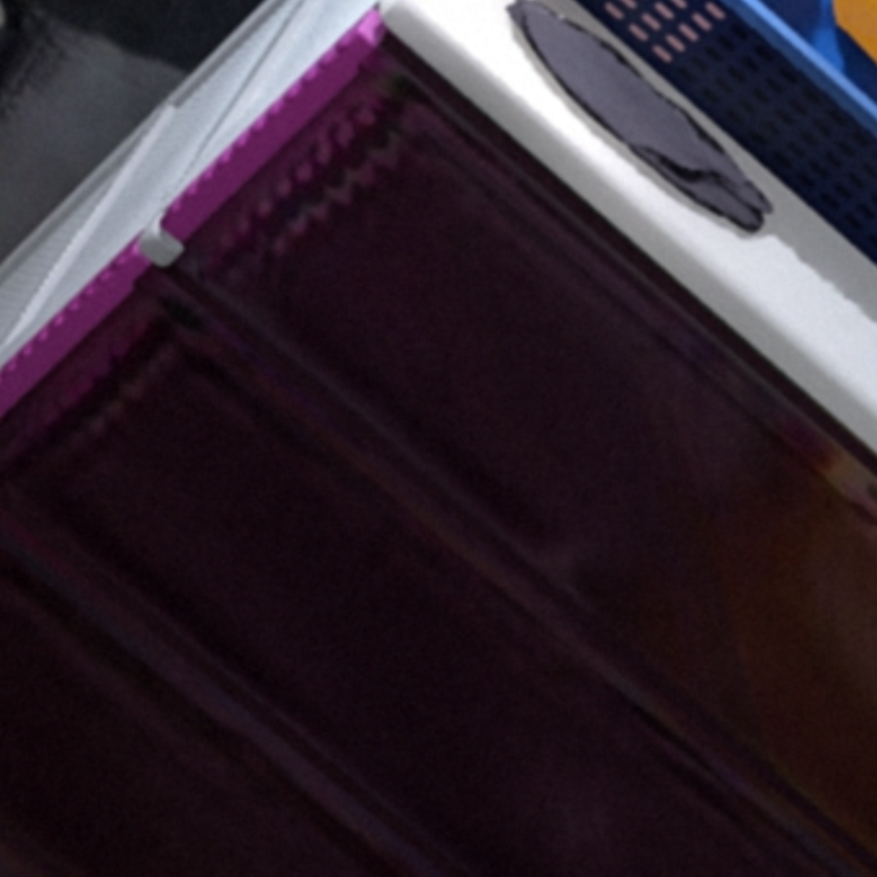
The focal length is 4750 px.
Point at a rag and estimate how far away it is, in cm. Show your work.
Location: (728, 187)
Opposite edges: (513, 2), (763, 224)
Size in the image = √((763 - 513)² + (224 - 2)²) = 334 px
True size ≈ 17.5 cm
Depth = focal length · true size / size in the image = 4750 · 17.5 / 334 = 248.9 cm
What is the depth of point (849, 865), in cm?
264.0
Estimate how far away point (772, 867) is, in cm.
266.4
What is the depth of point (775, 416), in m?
2.475
